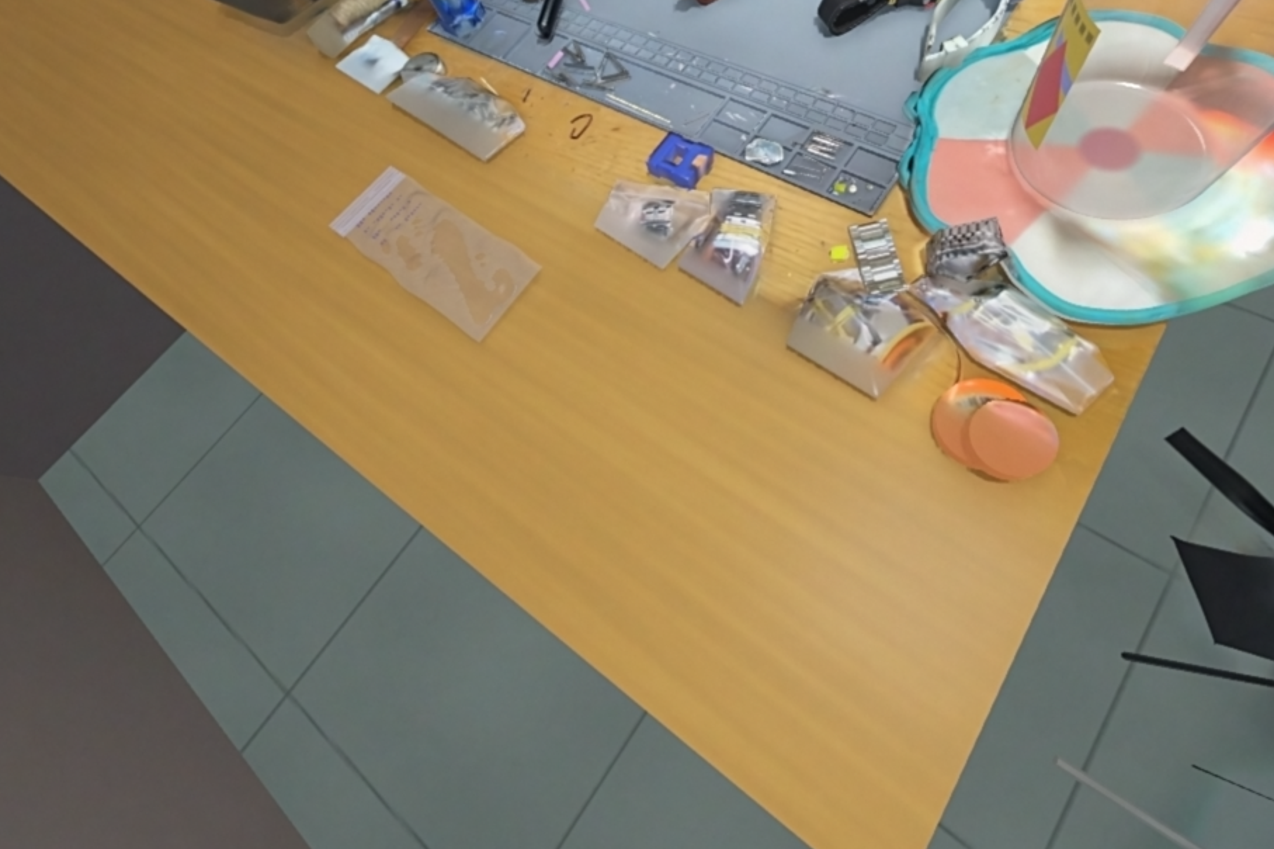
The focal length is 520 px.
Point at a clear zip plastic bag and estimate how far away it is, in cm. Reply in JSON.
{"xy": [410, 252], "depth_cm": 36.7}
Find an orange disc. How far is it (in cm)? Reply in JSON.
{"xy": [965, 423], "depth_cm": 27.1}
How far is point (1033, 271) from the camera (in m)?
0.293
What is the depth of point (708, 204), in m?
0.351
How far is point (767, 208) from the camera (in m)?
0.338
